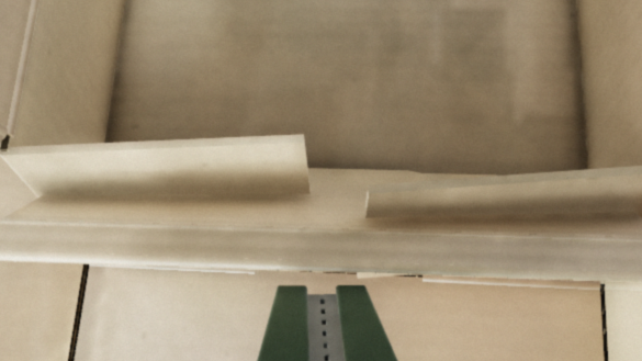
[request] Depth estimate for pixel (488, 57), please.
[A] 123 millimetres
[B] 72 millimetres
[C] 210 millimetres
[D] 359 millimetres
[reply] [C]
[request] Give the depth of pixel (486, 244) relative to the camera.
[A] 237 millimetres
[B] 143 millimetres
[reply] [B]
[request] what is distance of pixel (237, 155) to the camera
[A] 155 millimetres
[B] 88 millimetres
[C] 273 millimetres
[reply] [A]
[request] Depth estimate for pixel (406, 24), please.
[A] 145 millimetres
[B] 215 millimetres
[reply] [B]
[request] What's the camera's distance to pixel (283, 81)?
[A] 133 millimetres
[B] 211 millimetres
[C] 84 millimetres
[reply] [B]
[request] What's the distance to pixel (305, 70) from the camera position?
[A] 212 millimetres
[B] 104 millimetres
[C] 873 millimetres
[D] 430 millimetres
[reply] [A]
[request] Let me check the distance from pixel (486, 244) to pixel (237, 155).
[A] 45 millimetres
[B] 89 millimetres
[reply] [A]
